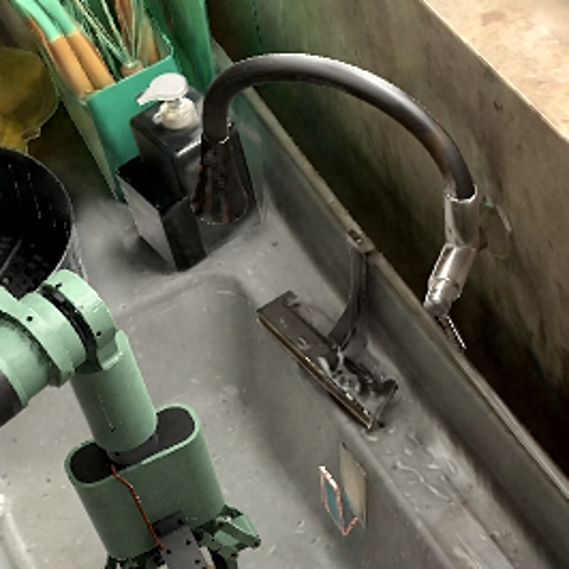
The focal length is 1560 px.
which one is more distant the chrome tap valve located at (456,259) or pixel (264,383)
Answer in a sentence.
It would be pixel (264,383).
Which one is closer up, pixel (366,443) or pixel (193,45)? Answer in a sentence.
Pixel (366,443) is nearer.
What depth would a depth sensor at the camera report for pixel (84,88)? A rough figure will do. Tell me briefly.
5 ft.
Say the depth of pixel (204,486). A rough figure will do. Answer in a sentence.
That's 4 ft.
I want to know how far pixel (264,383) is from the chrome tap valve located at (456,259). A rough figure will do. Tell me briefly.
Looks like 1 ft.
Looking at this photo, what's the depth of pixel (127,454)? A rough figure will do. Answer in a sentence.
I'd estimate 4 ft.
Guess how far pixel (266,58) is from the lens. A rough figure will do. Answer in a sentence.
Pixel (266,58) sits about 4 ft away.
